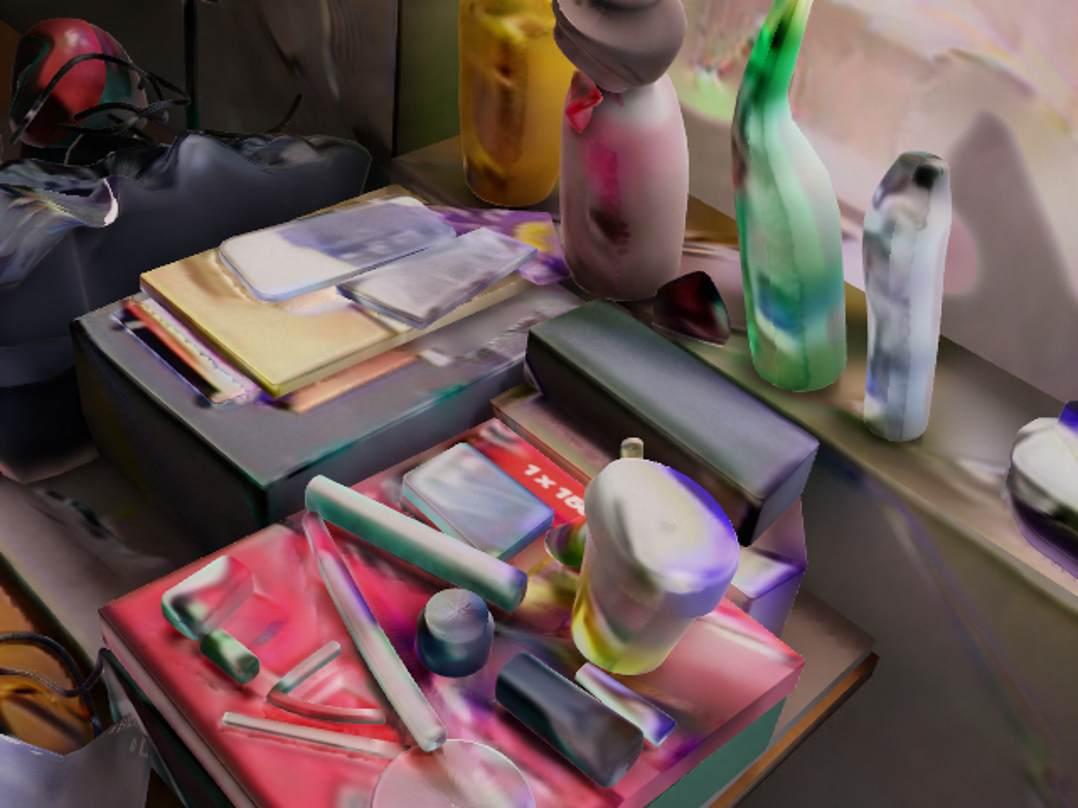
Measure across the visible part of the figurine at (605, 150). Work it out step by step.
True size ≈ 7.0 cm
Edge pixels: (561, 151), (686, 149)
Size in the image = √((686 − 561)² + (151 − 149)²) = 125 px
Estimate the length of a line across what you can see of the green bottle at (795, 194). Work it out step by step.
True size ≈ 5.0 cm
Edge pixels: (734, 201), (833, 191)
Size in the image = √((833 − 734)² + (201 − 191)²) = 100 px
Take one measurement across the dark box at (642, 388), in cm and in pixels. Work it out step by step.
True size ≈ 16.7 cm
Edge pixels: (550, 318), (793, 502)
Size in the image = √((793 − 550)² + (502 − 318)²) = 305 px
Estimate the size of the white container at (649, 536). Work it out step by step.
True size ≈ 9.4 cm
Edge pixels: (645, 673), (668, 466)
Size in the image = √((668 − 645)² + (673 − 466)²) = 208 px
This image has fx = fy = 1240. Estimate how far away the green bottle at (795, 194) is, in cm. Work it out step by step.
Distance from the camera = focal length × true size / size in the image = 1240 × 5.0 / 100 = 62.0 cm
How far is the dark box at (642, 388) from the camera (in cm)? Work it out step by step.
Distance from the camera = focal length × true size / size in the image = 1240 × 16.7 / 305 = 67.9 cm
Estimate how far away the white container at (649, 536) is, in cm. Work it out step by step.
Distance from the camera = focal length × true size / size in the image = 1240 × 9.4 / 208 = 56.0 cm
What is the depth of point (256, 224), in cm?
78.1
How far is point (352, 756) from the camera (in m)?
0.508
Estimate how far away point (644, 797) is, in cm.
52.2
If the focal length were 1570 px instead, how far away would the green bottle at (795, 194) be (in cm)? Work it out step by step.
Distance from the camera = focal length × true size / size in the image = 1570 × 5.0 / 100 = 78.5 cm
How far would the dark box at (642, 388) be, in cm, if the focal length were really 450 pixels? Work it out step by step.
Distance from the camera = focal length × true size / size in the image = 450 × 16.7 / 305 = 24.6 cm
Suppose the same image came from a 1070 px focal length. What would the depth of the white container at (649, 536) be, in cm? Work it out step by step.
Distance from the camera = focal length × true size / size in the image = 1070 × 9.4 / 208 = 48.4 cm
